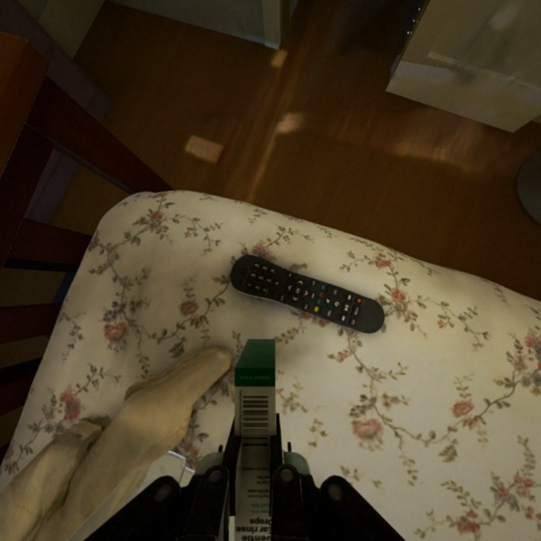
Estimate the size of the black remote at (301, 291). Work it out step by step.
Real span ~ 19.3 cm
Opposite edges: (231, 268), (384, 319)
Span in the image = sqrt((384 - 231)**2 + (319 - 268)**2) = 161 px
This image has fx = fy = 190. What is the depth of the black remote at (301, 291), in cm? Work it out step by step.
Depth = focal length * real span / span in the image = 190 * 19.3 / 161 = 22.8 cm
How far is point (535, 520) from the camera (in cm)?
21.4
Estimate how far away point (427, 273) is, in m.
0.265
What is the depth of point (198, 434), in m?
0.250
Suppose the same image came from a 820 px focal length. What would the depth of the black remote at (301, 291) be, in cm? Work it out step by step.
Depth = focal length * real span / span in the image = 820 * 19.3 / 161 = 98.3 cm
